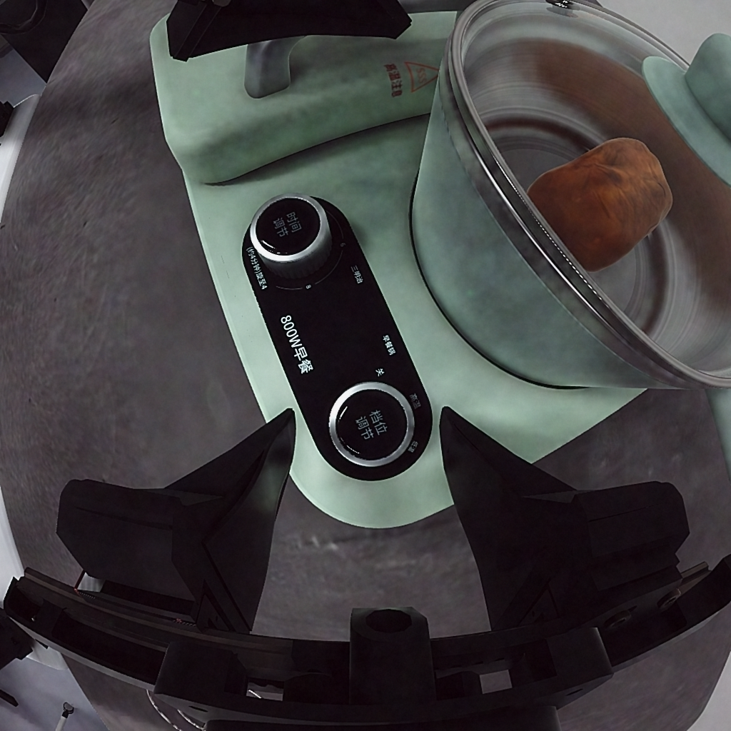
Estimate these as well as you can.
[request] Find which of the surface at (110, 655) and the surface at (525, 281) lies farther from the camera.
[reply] The surface at (525, 281)
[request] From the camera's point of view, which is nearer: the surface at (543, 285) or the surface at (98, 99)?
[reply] The surface at (543, 285)
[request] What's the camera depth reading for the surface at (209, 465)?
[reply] Around 3 inches
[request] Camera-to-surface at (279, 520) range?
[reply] Around 8 inches
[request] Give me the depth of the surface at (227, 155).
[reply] Around 5 inches
